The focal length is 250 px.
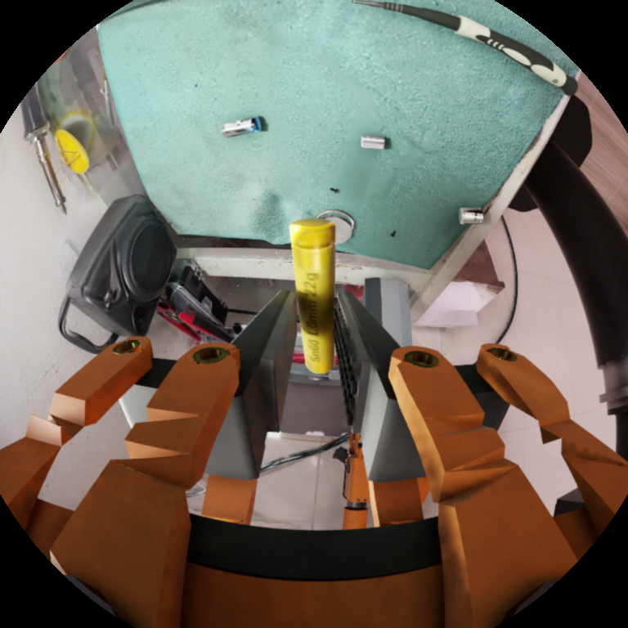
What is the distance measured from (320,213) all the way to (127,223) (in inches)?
7.30

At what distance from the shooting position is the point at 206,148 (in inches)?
6.13

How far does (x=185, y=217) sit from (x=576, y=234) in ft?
1.985

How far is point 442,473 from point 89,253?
265 mm

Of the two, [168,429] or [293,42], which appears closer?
[168,429]

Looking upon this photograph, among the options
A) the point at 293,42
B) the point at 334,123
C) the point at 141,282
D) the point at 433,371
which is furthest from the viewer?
the point at 141,282

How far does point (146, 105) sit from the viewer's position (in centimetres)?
11.0

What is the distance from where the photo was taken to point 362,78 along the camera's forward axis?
103 millimetres

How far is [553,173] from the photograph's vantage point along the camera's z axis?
277mm

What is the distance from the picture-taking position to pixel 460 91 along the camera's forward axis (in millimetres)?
94

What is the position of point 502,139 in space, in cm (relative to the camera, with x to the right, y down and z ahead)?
(13.9, -12.9, 11.4)

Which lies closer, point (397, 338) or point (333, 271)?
point (333, 271)

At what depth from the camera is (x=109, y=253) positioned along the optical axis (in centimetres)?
16.4

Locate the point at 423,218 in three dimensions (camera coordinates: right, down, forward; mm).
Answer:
(102, -89, 207)

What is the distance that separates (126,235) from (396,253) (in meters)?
0.276

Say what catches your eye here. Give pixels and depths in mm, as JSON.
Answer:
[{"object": "yellow solder tube", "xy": [305, 235], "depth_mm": 84}, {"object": "soldering iron", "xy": [61, 198], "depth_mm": 134}, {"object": "black portable speaker", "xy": [123, 265], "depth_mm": 179}]

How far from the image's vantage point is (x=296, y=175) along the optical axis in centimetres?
18.1

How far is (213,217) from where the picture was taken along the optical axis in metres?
0.230
